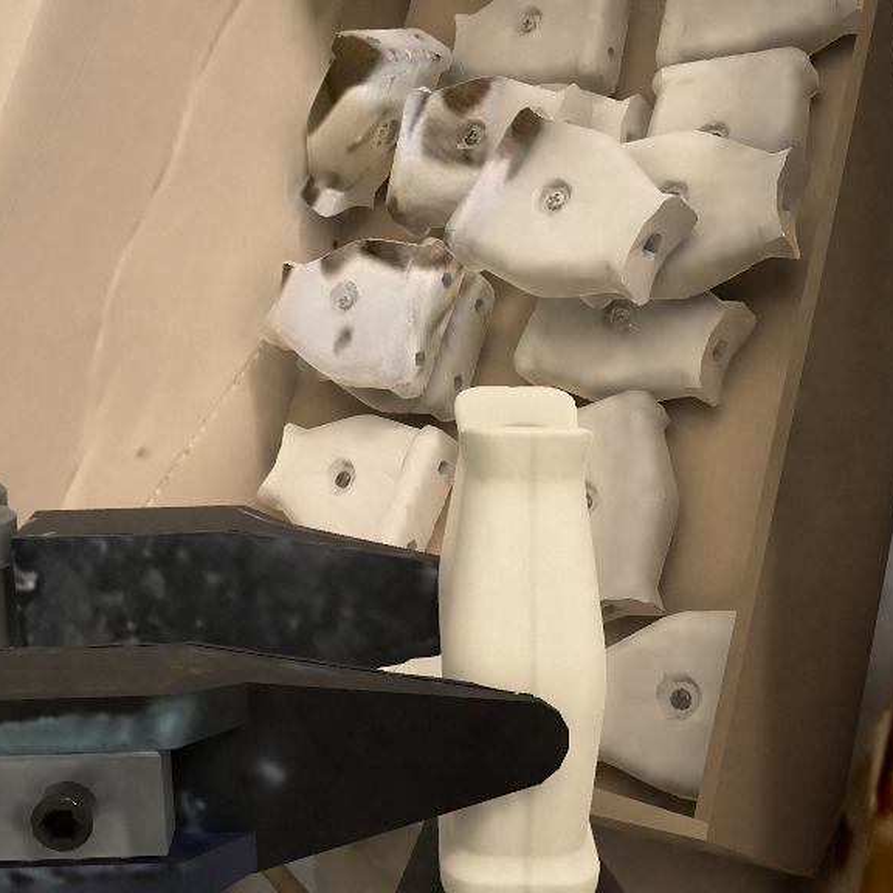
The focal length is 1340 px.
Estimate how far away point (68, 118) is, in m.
0.294
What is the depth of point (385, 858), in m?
0.296
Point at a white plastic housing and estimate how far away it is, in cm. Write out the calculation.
Pixel: (520, 456)
Edges: (440, 639), (604, 639)
Size in pixels = 604 − 440 = 164 px
Physical size ≈ 1.5 cm
Depth = focal length × physical size / size in pixels = 1340 × 1.5 / 164 = 12.3 cm
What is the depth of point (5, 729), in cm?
11.0
